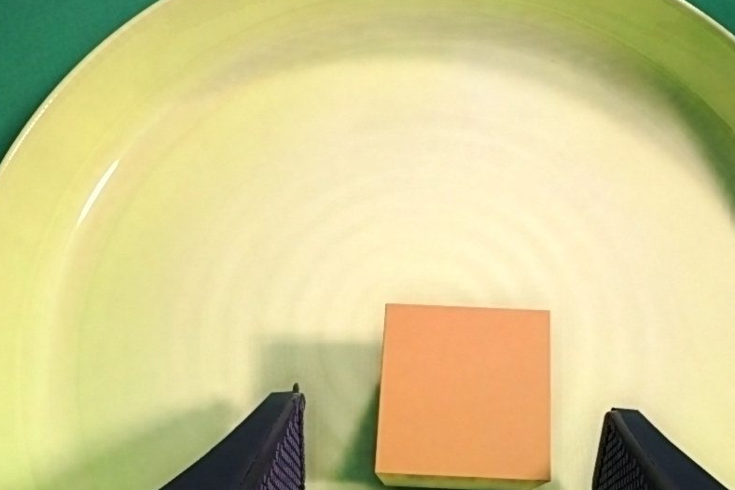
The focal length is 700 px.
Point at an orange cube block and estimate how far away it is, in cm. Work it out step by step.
Location: (446, 408)
Edge pixels: (462, 488), (470, 307)
Size in the image = √((470 - 462)² + (488 - 307)²) = 181 px
Physical size ≈ 3.4 cm
Depth = focal length × physical size / size in the image = 700 × 3.4 / 181 = 13.1 cm
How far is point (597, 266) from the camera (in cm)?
15.9
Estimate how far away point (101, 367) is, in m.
0.15
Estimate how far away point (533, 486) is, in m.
0.13
